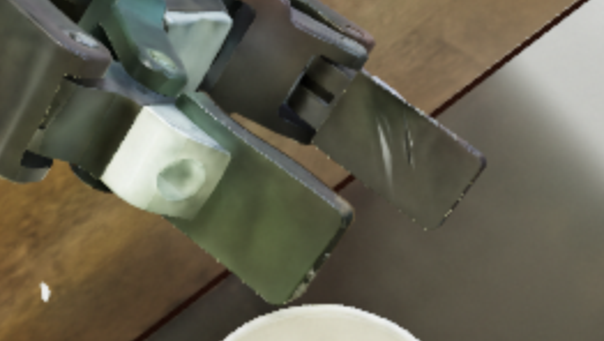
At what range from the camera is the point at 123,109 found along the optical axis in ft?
0.733

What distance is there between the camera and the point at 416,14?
0.553 metres

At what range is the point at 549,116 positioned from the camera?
1.714ft

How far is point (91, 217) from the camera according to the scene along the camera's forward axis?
0.542 metres

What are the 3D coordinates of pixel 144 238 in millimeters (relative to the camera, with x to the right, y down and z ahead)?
(-65, 28, 532)

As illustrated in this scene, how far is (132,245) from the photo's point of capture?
53.1 centimetres

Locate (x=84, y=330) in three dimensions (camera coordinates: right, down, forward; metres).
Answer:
(-0.088, 0.065, 0.517)

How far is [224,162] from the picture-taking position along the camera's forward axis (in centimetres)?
23.0

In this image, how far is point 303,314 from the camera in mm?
391

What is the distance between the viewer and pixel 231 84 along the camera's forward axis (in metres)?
0.316

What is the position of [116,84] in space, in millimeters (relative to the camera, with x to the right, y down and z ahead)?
(-32, -15, 225)

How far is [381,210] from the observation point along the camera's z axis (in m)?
0.517
